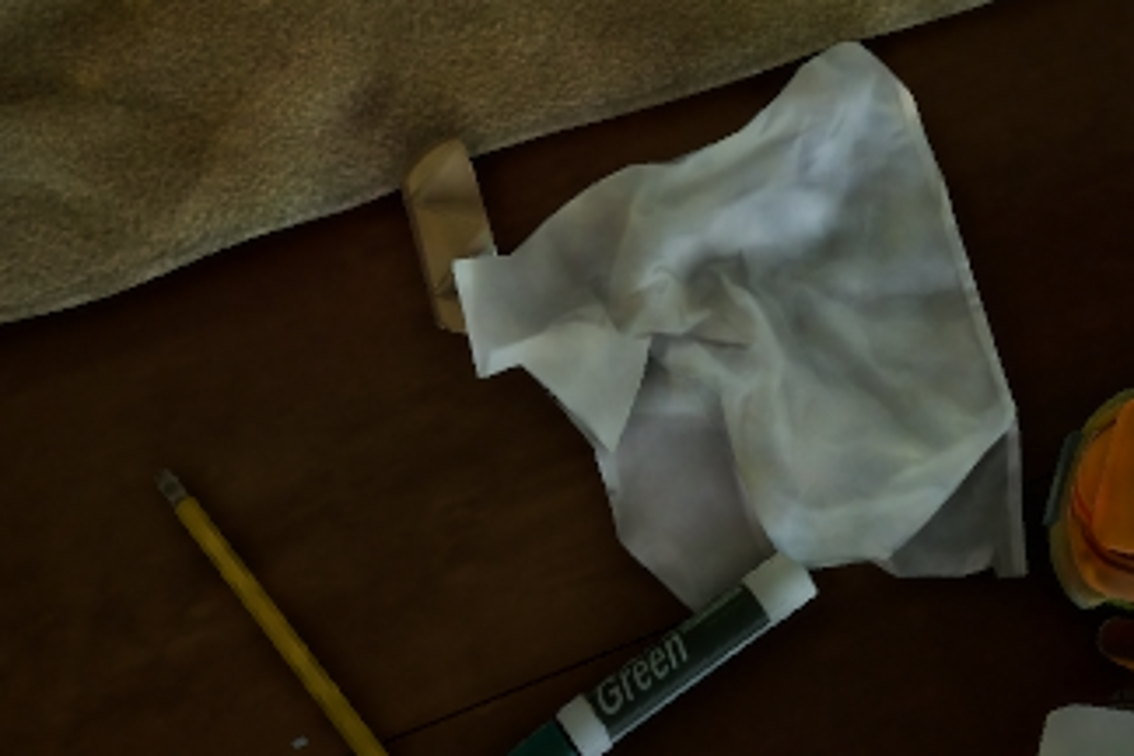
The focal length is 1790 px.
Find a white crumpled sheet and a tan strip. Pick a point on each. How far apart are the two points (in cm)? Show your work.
White crumpled sheet: at (799, 264), depth ≈ 62.6 cm
Tan strip: at (456, 204), depth ≈ 64.4 cm
Difference in the image plane ≈ 12.4 cm
Depth difference = 64.4 - 62.6 = 1.8 cm
Distance = sqrt(difference in the image plane^2 + depth difference^2) = sqrt(12.4^2 + 1.8^2) = 12.5 cm
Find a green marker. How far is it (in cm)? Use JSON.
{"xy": [750, 607], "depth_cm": 58.5}
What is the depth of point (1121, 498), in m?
0.544
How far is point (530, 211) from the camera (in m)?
0.654
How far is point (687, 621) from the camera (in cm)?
59.0
